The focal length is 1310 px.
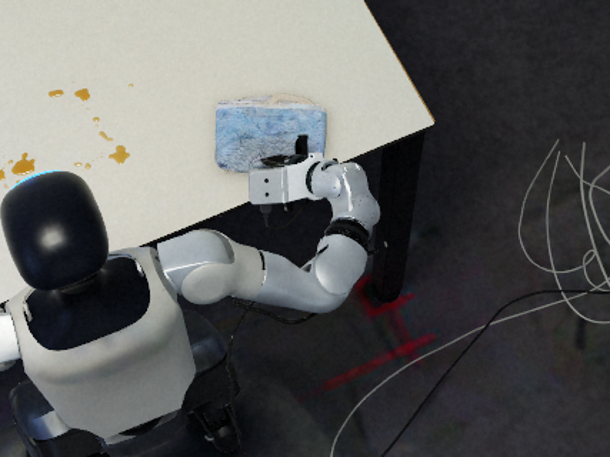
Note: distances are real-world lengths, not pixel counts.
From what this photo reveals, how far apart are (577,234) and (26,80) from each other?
1281mm

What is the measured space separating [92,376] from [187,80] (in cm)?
62.2

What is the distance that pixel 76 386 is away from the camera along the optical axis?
164.1 cm

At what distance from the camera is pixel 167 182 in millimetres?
2007

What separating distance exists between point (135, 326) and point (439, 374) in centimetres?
120.0

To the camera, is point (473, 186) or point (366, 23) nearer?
point (366, 23)

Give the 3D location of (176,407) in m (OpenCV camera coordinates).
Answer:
(-0.179, 0.249, 1.818)

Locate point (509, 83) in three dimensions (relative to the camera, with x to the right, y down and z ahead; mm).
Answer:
(463, -329, 2970)

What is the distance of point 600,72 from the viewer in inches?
117.33

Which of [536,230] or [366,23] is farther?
[536,230]

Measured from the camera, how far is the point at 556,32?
3028 millimetres

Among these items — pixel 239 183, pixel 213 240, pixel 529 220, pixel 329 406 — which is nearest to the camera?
pixel 213 240

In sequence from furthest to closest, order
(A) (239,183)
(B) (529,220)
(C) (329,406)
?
(B) (529,220), (C) (329,406), (A) (239,183)

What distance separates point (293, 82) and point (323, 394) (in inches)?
32.17

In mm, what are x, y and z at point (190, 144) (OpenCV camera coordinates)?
(-178, -130, 2035)

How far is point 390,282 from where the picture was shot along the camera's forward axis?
2.65 m

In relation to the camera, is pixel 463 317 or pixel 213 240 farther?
pixel 463 317

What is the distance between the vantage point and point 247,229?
282.3 centimetres

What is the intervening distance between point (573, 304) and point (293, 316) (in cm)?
58.5

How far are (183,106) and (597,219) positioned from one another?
3.695 ft

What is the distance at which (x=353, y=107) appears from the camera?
2.06 m

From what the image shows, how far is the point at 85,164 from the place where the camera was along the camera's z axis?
202.2cm

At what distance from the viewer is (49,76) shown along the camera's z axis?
209.1 centimetres
